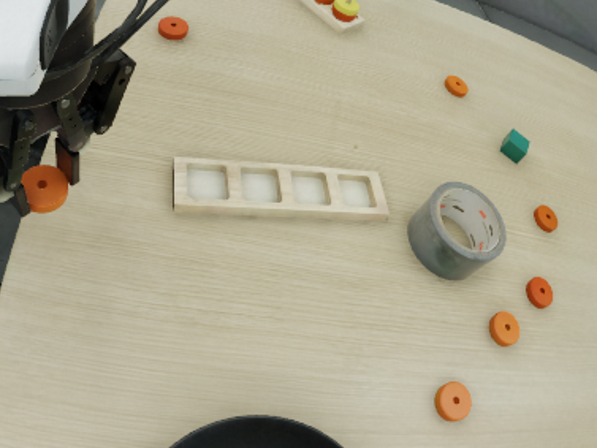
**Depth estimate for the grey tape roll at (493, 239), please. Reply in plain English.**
The z-distance from the camera to the grey tape roll at (493, 239) is 506mm.

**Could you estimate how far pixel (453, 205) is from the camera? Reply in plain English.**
The picture puts pixel (453, 205) at a depth of 537mm.

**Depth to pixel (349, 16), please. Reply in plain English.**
The scene depth at pixel (349, 16) is 670mm.

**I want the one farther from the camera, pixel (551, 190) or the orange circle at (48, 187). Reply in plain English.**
Seen from the camera, of pixel (551, 190) and the orange circle at (48, 187) the further one is pixel (551, 190).

